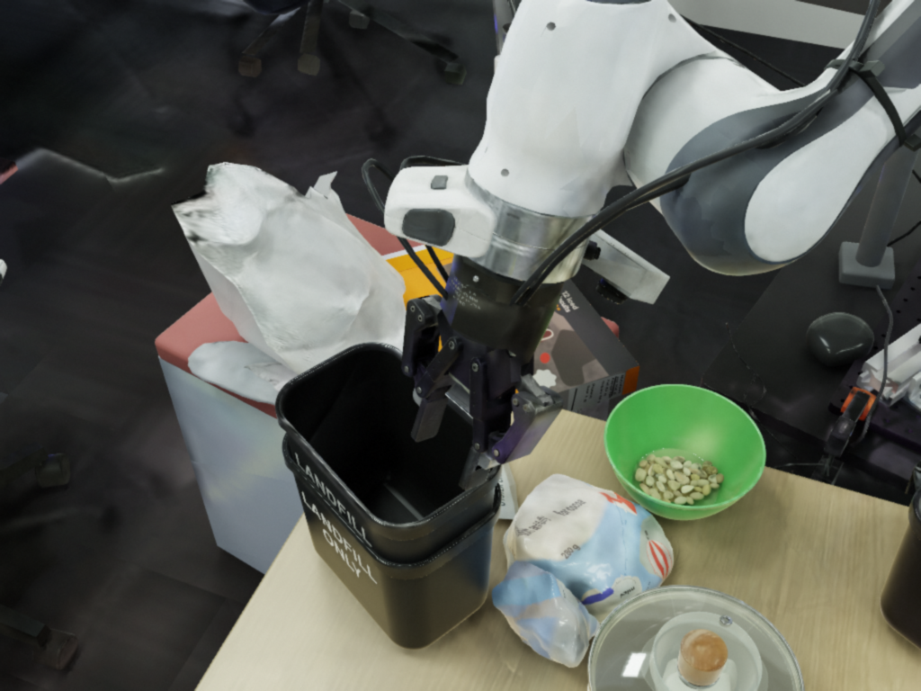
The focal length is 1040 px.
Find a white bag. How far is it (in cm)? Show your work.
Location: (303, 247)
Endpoints: (210, 288), (394, 268)
Size in pixels = sqrt((394 - 210)^2 + (288 - 268)^2) = 185 px
Physical size ≈ 24.6 cm
Distance from the camera = focal length * physical size / size in pixels = 1040 * 24.6 / 185 = 138.3 cm
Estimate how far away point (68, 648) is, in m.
1.731
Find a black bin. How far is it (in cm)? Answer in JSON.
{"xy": [406, 612], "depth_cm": 87.4}
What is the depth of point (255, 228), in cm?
124.3
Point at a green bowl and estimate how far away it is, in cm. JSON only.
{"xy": [738, 450], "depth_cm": 105.6}
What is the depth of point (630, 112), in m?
0.599
